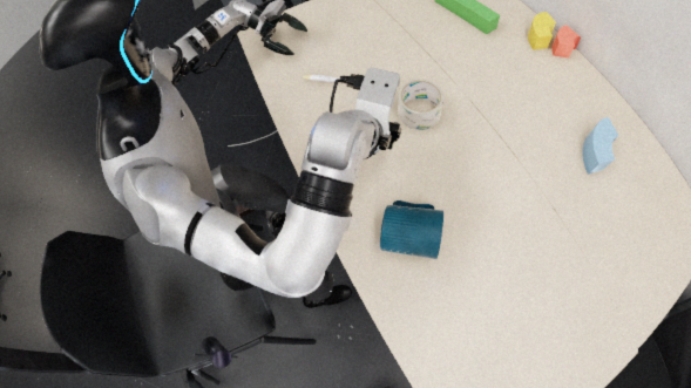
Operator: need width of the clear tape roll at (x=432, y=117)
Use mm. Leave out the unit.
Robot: 83
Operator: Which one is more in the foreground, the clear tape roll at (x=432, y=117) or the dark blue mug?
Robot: dark blue mug
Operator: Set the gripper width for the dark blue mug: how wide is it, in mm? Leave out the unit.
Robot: 93
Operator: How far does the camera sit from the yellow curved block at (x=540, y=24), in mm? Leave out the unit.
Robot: 717
